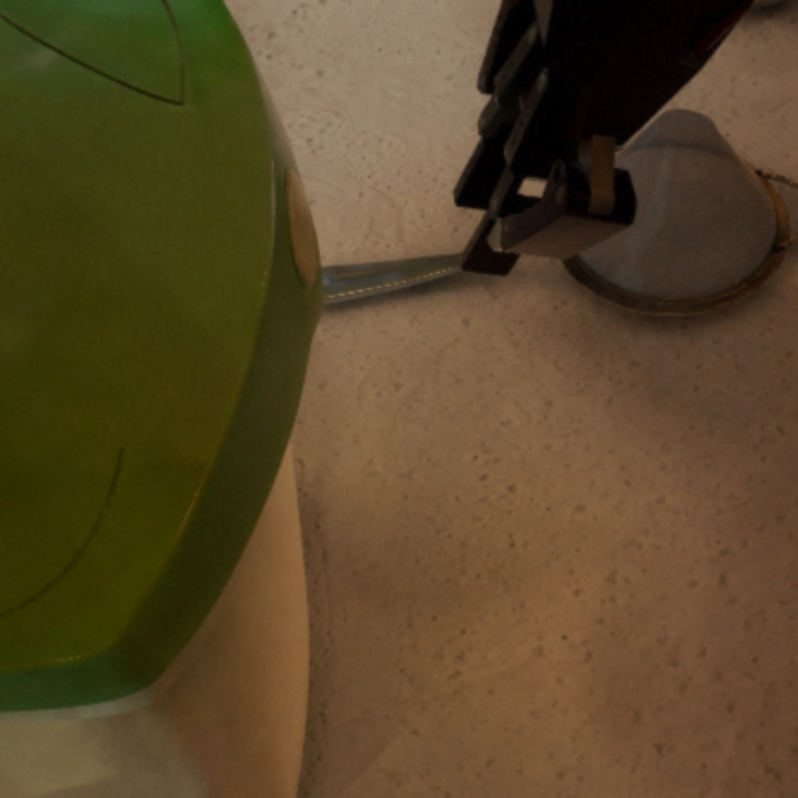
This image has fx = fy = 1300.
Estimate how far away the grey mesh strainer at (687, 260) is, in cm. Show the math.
Actual size ≈ 7.2 cm
Edge pixels: (657, 315), (744, 160)
Apparent size = √((744 - 657)² + (315 - 160)²) = 178 px
Distance from the camera = focal length × actual size / apparent size = 1300 × 7.2 / 178 = 52.6 cm
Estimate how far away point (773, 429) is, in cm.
50.0
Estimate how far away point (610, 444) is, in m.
0.51
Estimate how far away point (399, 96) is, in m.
0.69
